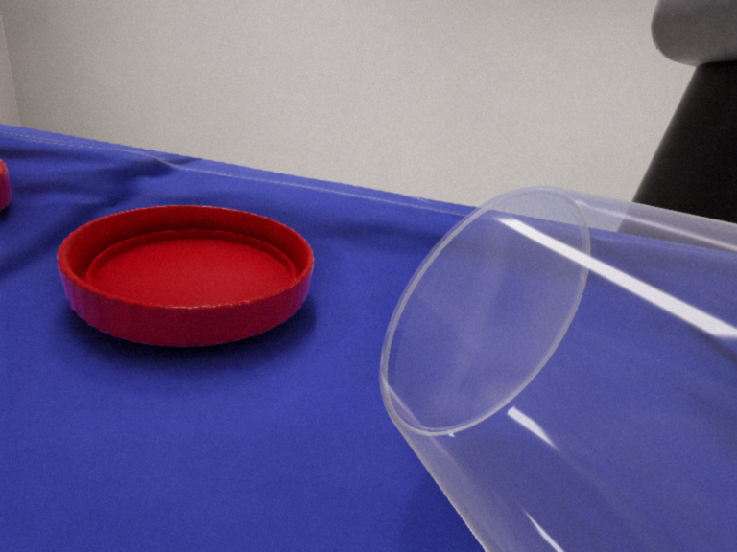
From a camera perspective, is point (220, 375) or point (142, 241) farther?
point (142, 241)

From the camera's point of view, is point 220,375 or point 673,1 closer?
point 220,375

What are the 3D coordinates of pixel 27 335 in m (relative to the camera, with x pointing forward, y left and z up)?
(0.072, 0.063, -0.011)

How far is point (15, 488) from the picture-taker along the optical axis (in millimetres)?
48

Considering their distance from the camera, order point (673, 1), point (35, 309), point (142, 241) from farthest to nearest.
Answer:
1. point (673, 1)
2. point (142, 241)
3. point (35, 309)

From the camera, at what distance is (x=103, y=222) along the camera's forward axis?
0.093m

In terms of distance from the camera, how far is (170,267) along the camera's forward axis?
0.312 feet

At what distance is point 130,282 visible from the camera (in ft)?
0.285

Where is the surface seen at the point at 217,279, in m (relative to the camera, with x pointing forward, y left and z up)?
(0.095, 0.037, -0.001)

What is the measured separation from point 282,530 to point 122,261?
75 millimetres

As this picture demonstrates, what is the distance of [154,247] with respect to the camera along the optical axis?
0.336 feet

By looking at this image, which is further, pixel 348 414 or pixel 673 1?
pixel 673 1

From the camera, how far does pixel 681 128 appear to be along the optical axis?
33.7 cm

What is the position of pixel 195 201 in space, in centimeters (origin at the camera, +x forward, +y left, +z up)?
(13.6, 6.1, 2.6)

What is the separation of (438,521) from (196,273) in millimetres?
74

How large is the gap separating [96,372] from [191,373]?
1.5cm

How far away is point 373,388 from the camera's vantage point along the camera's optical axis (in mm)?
76

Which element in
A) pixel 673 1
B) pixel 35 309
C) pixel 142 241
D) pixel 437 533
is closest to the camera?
pixel 437 533

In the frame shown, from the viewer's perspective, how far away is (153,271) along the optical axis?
3.63 inches

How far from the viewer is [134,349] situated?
2.91 inches

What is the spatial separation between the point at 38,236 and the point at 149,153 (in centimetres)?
8.3

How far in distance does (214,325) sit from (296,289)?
19mm
